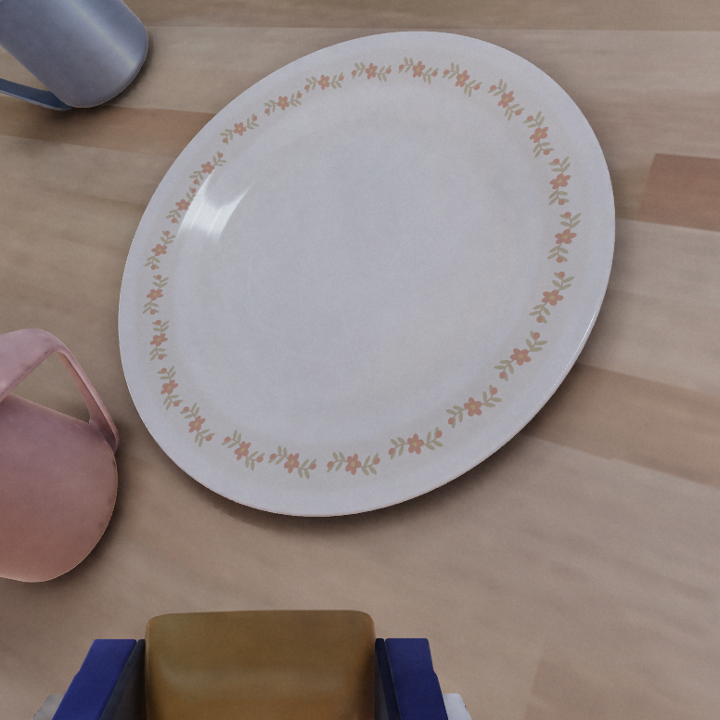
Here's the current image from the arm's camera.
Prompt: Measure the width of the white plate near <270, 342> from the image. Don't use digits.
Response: two hundred forty-nine millimetres

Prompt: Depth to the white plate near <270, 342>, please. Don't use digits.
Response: three hundred eighty-one millimetres

